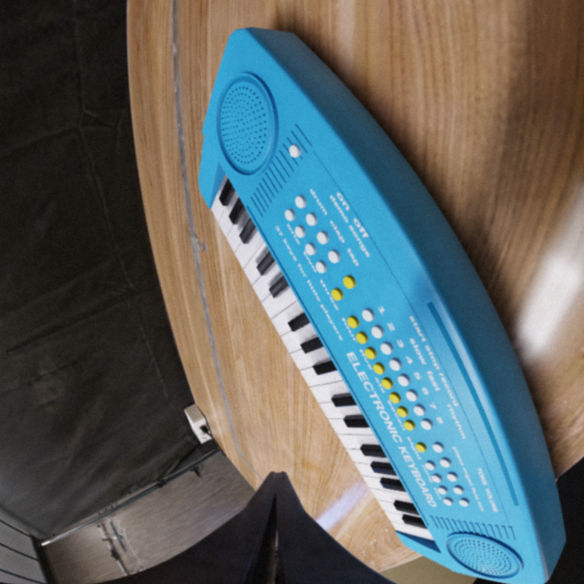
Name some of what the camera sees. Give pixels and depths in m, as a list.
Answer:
- white power outlet box [200, 431]: 0.941 m
- blue keyboard [416, 446]: 0.158 m

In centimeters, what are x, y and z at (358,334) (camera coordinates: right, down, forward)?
(3.5, 2.2, 16.4)

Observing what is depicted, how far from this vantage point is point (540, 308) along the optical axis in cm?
12.1

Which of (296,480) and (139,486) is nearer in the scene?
(296,480)

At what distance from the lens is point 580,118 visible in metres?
0.076

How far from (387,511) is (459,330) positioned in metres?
0.225

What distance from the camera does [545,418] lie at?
5.15 inches

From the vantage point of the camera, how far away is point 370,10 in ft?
0.395

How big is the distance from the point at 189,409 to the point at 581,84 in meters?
1.093

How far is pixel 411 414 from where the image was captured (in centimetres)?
15.6

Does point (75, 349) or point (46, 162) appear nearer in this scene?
point (46, 162)

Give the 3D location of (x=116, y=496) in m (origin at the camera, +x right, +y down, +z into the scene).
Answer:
(-0.658, 0.777, 0.890)

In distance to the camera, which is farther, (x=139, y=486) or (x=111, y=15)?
(x=139, y=486)

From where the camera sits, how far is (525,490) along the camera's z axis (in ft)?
0.357

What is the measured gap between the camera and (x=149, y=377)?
80.3 cm

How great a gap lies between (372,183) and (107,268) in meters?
0.644

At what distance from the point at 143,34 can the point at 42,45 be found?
0.729 feet

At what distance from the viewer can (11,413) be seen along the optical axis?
1.772 ft
